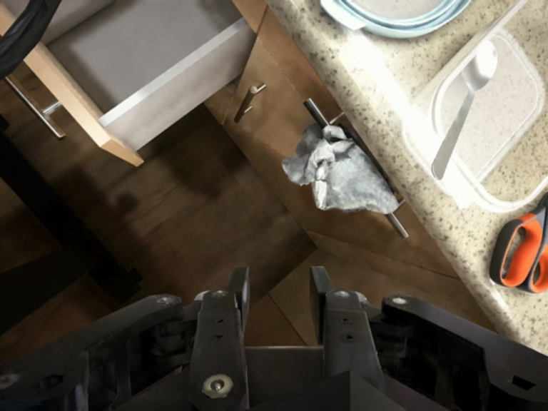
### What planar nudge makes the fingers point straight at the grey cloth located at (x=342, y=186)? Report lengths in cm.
Translate 7.9cm right and 3.6cm up.

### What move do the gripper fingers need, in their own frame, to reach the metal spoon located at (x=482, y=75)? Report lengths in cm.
To get to the metal spoon: 20.2cm right, 14.7cm up and 17.5cm forward.

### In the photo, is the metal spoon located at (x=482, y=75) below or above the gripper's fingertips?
The metal spoon located at (x=482, y=75) appears above the gripper's fingertips in the photo.

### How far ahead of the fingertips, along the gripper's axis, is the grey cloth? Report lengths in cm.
23.2cm ahead.

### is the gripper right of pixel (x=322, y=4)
no

